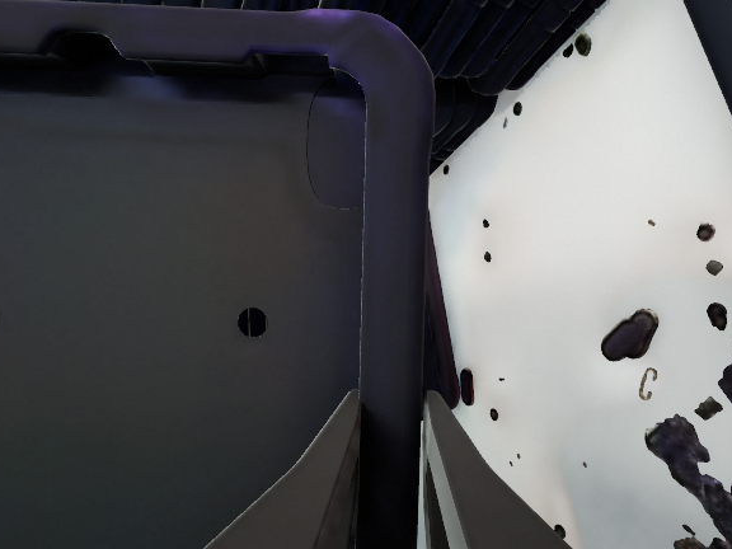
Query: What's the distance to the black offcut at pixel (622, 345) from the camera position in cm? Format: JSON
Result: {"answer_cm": 24.4}
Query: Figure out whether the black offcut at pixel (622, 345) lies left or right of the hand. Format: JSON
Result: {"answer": "right"}
